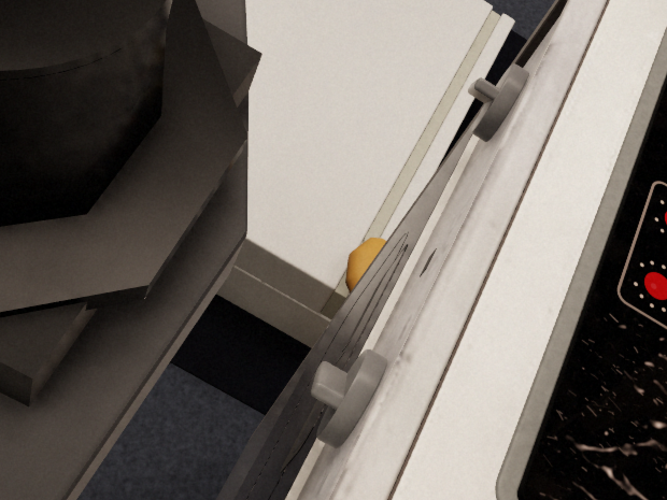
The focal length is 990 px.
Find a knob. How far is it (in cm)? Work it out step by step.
Pixel: (370, 369)
Edges: (316, 434), (361, 352)
Apparent size = √((361 − 316)² + (434 − 352)²) = 94 px
Actual size ≈ 3.6 cm
Depth = focal length × actual size ÷ apparent size = 990 × 3.6 ÷ 94 = 37.9 cm
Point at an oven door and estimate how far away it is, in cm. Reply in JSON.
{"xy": [359, 326], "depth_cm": 52.0}
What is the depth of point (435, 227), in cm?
50.4
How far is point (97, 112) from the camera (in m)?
0.248
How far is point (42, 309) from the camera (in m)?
0.265
